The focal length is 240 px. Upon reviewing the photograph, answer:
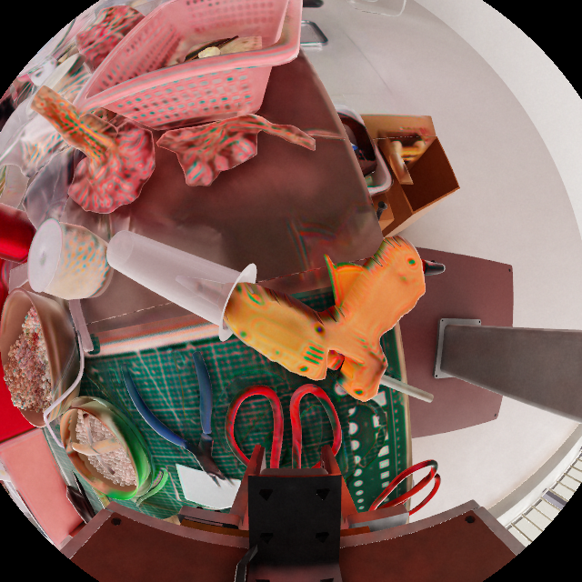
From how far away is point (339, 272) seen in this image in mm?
158

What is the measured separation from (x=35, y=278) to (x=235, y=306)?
172 millimetres

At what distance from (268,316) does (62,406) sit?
0.23 metres

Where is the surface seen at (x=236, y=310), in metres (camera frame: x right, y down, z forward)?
(-0.033, 0.012, 0.145)

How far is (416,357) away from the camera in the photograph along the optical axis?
59.1 cm

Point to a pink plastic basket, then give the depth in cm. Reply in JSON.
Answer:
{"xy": [146, 82], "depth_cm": 9.6}

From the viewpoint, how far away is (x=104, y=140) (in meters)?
0.14

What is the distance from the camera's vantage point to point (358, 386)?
152mm

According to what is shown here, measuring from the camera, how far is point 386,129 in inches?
21.65

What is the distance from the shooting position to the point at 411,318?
599mm

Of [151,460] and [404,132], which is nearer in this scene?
[151,460]

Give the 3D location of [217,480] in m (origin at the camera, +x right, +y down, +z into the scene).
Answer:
(-0.066, 0.172, 0.163)

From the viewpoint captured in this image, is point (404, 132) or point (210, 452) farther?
point (404, 132)

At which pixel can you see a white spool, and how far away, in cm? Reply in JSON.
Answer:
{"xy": [73, 265], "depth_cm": 12.8}

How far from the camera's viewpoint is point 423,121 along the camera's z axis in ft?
1.84

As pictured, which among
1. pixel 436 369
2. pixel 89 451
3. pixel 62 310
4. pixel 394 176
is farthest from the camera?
pixel 436 369

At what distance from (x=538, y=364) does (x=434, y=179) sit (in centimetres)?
63.4

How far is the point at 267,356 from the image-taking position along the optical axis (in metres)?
0.15

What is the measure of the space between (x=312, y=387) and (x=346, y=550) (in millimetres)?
124
